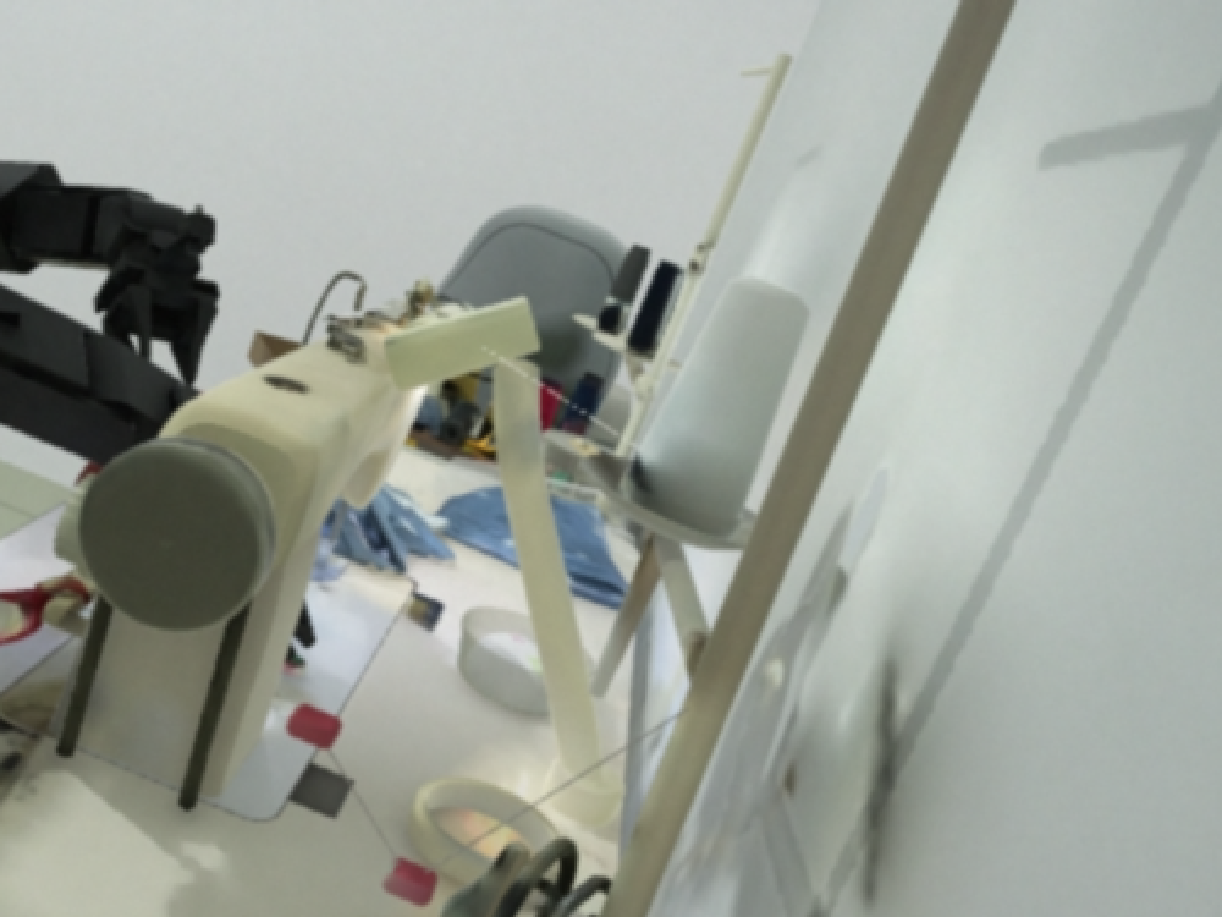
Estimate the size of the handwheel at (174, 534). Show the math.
Physical size ~ 9.9 cm
Edge pixels: (108, 601), (248, 462)
Size in the image = sqrt((248 - 108)**2 + (601 - 462)**2) = 197 px
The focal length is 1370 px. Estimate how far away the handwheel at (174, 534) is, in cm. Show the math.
Distance = focal length * physical size / size in the image = 1370 * 9.9 / 197 = 68.8 cm
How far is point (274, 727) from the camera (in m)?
0.882
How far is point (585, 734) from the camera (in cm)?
91.0
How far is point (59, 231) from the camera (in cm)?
138.3
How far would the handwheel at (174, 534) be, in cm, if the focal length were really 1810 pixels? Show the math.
Distance = focal length * physical size / size in the image = 1810 * 9.9 / 197 = 91.0 cm
